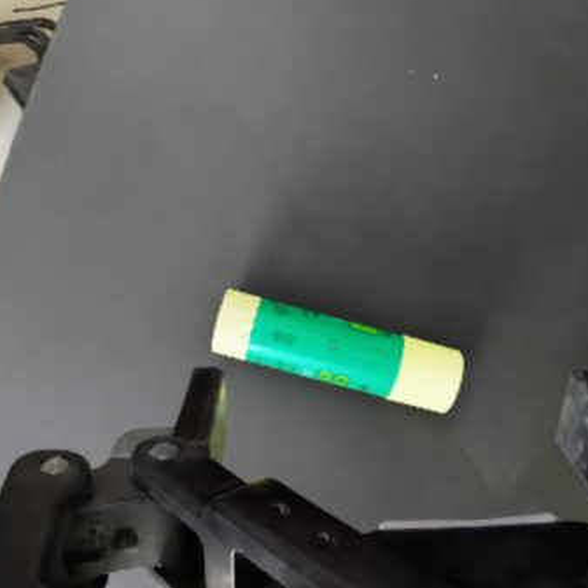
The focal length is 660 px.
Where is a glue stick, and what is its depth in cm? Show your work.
Position in the image: (244, 336)
Edges: (217, 319), (400, 368)
Span in pixels = √((400 - 217)² + (368 - 319)²) = 189 px
True span ≈ 8.5 cm
Distance from the camera = focal length × true span / span in pixels = 660 × 8.5 / 189 = 29.7 cm
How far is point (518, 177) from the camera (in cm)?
32.7
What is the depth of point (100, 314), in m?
0.324
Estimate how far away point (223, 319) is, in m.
0.293
